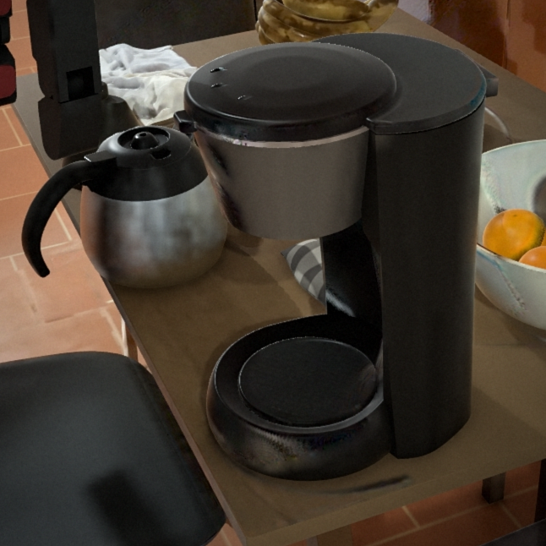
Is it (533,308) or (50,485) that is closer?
(533,308)

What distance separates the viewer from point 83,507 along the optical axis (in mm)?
1183

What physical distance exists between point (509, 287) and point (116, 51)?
31.83 inches

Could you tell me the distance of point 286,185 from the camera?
2.254 feet

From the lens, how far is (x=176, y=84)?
135.9cm

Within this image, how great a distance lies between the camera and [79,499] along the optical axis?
1194 mm

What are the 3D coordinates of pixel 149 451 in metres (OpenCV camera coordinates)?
(-0.143, 0.206, 1.247)

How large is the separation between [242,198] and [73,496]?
609mm

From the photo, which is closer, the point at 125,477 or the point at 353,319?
the point at 353,319

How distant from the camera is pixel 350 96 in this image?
68.0 cm

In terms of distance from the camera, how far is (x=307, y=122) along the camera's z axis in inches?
25.93

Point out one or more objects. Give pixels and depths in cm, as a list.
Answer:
- black carafe lid [133,152]: 99.4 cm
- black coffee machine [264,141]: 66.6 cm

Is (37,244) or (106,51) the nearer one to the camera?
(37,244)

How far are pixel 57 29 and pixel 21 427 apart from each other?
63.7 cm

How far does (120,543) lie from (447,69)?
63.4cm

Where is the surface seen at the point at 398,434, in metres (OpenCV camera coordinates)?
(0.094, 0.120, 0.808)

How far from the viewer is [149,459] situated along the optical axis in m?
1.236

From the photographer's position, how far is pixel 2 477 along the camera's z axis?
1242 mm
